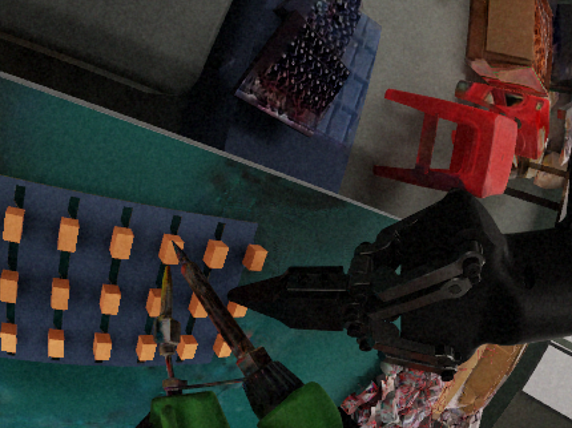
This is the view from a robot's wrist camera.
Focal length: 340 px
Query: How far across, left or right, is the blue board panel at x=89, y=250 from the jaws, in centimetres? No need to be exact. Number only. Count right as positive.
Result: -7
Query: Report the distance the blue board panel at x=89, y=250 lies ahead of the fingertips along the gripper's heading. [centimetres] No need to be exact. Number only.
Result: 4
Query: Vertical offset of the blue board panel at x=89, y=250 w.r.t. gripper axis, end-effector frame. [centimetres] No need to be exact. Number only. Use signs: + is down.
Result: -5
